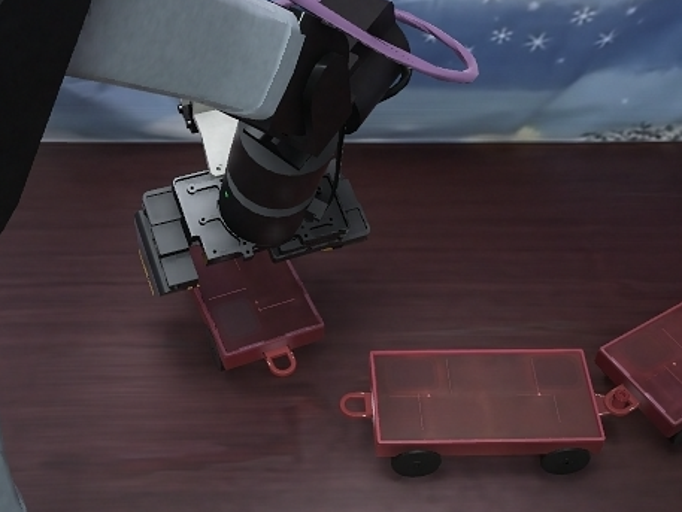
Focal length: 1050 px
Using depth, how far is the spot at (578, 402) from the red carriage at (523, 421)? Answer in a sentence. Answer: The actual distance between the spot at (578, 402) and the red carriage at (523, 421) is close to 4.2 centimeters.
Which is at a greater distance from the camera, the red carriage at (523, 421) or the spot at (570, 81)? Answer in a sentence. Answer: Between the red carriage at (523, 421) and the spot at (570, 81), the one lying at greater depth is the spot at (570, 81).
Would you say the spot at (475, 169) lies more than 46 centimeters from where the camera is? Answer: yes
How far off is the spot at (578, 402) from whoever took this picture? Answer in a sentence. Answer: The picture puts the spot at (578, 402) at a depth of 69.9 centimeters.
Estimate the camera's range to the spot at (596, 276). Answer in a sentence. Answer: From where the picture was taken, the spot at (596, 276) is about 83.3 centimeters away.
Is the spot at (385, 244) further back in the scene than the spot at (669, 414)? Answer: yes
